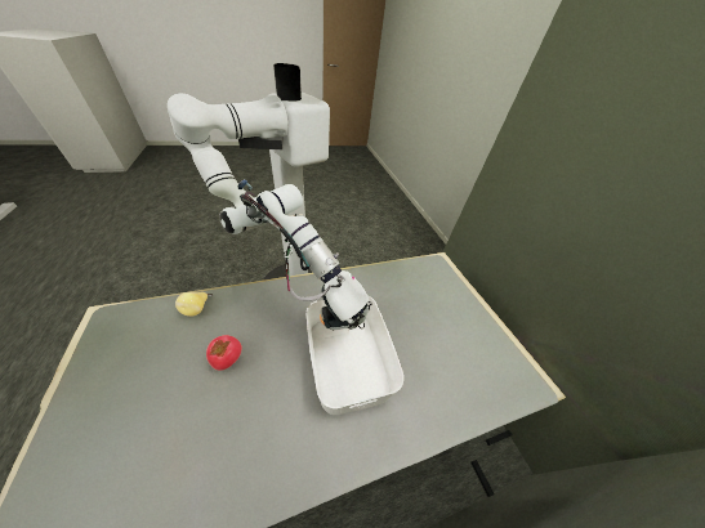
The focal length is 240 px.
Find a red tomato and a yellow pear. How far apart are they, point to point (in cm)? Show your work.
Red tomato: at (219, 349), depth ≈ 59.4 cm
Yellow pear: at (187, 305), depth ≈ 67.7 cm
Gap across the image ≈ 16.4 cm
Depth gap = 67.7 - 59.4 = 8.3 cm
Total distance = √(gap across the image² + depth gap²) = √(16.4² + 8.3²) = 18.4 cm
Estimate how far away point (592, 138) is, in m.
0.778
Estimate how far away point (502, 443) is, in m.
1.244
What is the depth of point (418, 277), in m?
0.924
